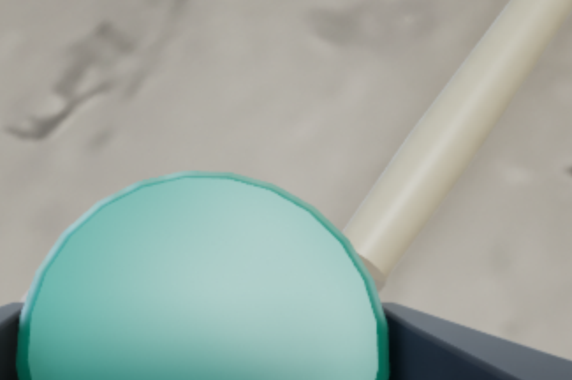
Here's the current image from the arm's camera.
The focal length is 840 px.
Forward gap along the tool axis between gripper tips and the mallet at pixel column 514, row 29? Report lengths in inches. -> ~9.8 in
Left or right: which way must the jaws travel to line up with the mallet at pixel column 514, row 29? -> right
